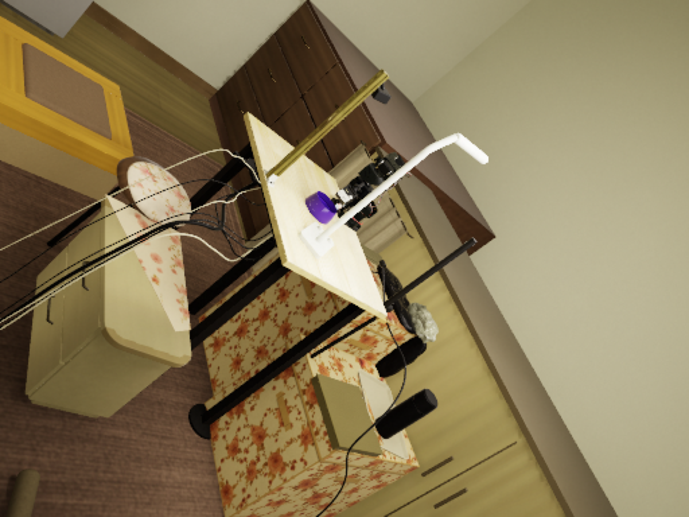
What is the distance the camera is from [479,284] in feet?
7.839

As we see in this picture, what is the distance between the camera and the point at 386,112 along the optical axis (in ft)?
9.846

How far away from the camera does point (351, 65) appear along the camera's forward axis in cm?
305.1

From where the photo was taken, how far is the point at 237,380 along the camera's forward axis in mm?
1891

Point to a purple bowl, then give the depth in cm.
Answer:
[318, 199], 163.0 cm

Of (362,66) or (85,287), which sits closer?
(85,287)

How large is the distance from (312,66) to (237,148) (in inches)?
22.87

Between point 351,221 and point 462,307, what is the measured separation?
50.0 centimetres

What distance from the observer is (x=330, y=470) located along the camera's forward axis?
1.675 meters

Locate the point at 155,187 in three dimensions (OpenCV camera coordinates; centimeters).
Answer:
(-53.3, -19.9, 169.6)

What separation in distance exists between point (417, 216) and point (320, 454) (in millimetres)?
1022

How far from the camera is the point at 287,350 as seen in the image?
175.6 cm

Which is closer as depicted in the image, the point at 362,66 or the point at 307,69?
the point at 307,69

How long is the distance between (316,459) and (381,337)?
503 mm

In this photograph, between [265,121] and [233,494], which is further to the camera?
[265,121]

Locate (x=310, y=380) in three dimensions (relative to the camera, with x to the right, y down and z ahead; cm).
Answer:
(-9.8, 34.7, 171.5)

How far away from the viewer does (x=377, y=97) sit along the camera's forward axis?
1.435m

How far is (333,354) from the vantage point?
1892 mm
